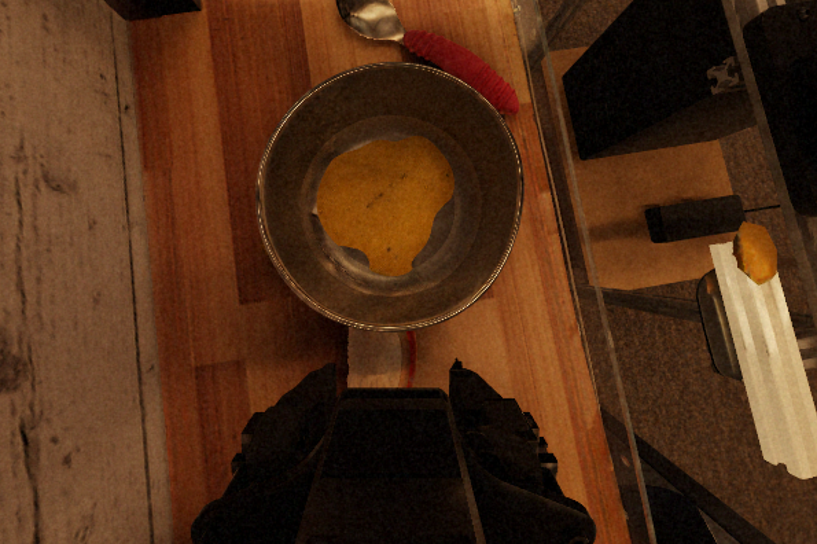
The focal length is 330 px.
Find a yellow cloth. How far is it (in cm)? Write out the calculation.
Position in the image: (397, 220)
Edge pixels: (353, 248), (414, 136)
Apparent span = √((414 − 353)² + (248 − 136)²) = 128 px
Real span ≈ 7.4 cm
Distance from the camera = focal length × real span ÷ apparent span = 330 × 7.4 ÷ 128 = 19.1 cm
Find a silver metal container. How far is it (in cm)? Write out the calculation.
Position in the image: (496, 199)
Edge pixels: (389, 61), (389, 332)
Apparent span = 332 − 61 = 271 px
Real span ≈ 12.1 cm
Distance from the camera = focal length × real span ÷ apparent span = 330 × 12.1 ÷ 271 = 14.7 cm
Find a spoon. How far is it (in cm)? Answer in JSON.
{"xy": [382, 22], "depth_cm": 21.1}
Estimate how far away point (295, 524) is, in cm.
8.2
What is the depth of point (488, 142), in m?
0.160
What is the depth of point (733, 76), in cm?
24.2
